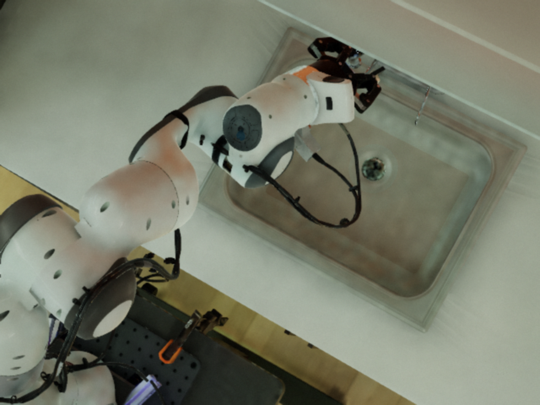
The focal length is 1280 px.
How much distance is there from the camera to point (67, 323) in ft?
5.488

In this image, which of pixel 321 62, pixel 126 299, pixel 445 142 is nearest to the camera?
pixel 126 299

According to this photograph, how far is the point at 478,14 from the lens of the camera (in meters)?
1.303

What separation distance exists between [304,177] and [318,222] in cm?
47.7

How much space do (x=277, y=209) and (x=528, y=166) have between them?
1.574 feet

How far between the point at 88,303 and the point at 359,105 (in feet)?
2.077

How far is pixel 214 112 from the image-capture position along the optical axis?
194.7 centimetres

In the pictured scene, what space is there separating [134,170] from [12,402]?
1.258 ft

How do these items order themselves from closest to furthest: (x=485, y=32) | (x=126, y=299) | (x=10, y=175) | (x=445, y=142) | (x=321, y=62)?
(x=485, y=32) → (x=126, y=299) → (x=321, y=62) → (x=445, y=142) → (x=10, y=175)

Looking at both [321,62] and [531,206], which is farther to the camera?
[531,206]

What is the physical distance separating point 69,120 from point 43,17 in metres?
0.209

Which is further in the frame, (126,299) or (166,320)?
(166,320)

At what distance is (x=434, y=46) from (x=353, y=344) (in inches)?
26.36

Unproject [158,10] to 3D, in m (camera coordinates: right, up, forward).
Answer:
(-0.208, 0.357, 2.380)

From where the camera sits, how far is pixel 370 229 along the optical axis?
7.737ft

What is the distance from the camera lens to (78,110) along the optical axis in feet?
7.837

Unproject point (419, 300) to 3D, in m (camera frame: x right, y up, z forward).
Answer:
(0.258, -0.170, 2.208)

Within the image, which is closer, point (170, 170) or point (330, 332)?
point (170, 170)

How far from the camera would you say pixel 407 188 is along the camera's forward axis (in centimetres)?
235.4

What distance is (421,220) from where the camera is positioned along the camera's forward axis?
2.340 meters

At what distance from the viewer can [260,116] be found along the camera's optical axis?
6.063 feet

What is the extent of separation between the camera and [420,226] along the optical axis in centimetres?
233.9

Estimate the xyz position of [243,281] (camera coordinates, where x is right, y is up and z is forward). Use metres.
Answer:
(-0.047, -0.141, 2.281)
